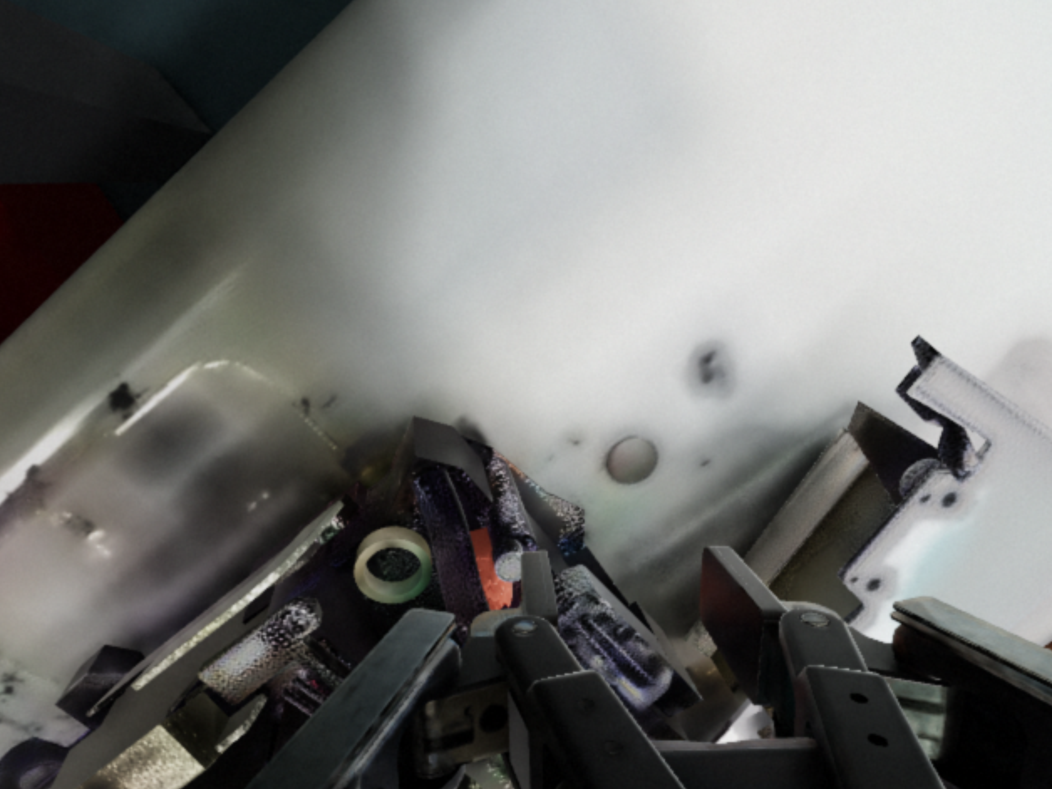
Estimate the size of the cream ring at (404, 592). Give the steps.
Actual size ≈ 3.4 cm
Edges: (392, 526), (392, 603)
Apparent size = 603 - 526 = 77 px
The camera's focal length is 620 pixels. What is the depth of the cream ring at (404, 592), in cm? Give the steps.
Depth = focal length × actual size / apparent size = 620 × 3.4 / 77 = 27.4 cm
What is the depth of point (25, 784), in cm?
34.5
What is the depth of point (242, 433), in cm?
29.1
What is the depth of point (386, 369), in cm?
29.0
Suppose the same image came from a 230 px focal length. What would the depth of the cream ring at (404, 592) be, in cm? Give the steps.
Depth = focal length × actual size / apparent size = 230 × 3.4 / 77 = 10.2 cm
